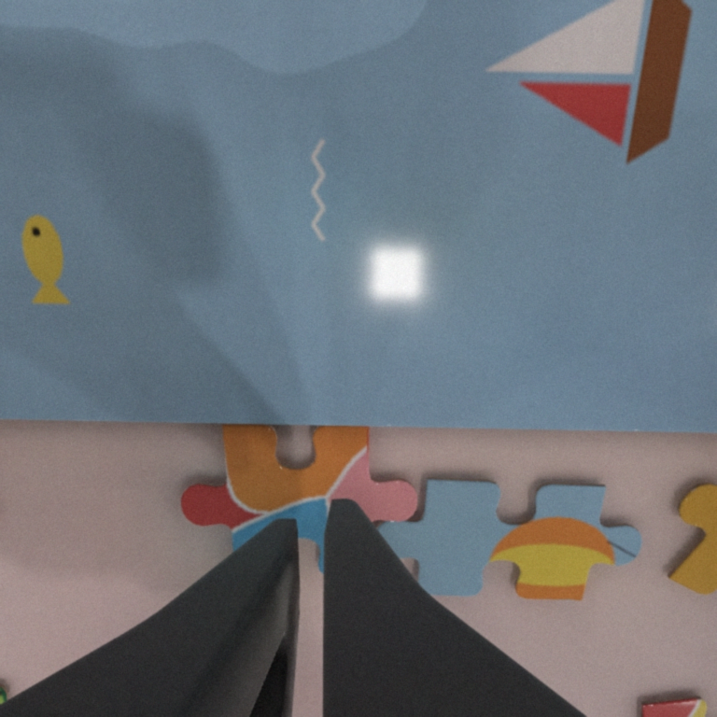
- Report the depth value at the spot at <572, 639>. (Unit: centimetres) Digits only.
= 10.3
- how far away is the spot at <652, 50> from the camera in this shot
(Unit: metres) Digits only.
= 0.069
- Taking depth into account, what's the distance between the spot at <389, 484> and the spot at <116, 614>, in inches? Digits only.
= 2.1
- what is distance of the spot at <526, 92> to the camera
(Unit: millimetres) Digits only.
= 70
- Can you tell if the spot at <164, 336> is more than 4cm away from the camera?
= yes
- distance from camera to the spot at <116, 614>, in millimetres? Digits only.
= 102
